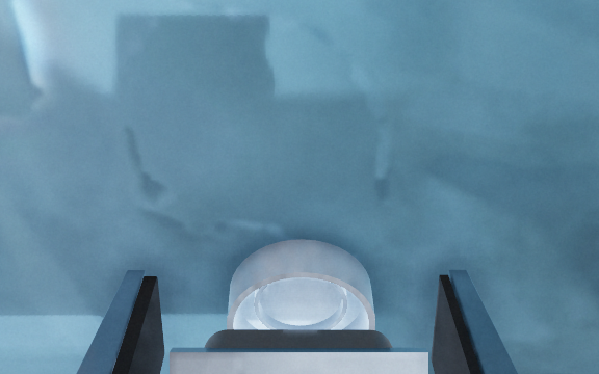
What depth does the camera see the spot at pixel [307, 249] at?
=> around 16.9 centimetres
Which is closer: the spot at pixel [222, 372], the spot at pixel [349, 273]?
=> the spot at pixel [222, 372]
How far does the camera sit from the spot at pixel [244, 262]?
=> around 17.4 centimetres
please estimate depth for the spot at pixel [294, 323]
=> around 18.7 centimetres
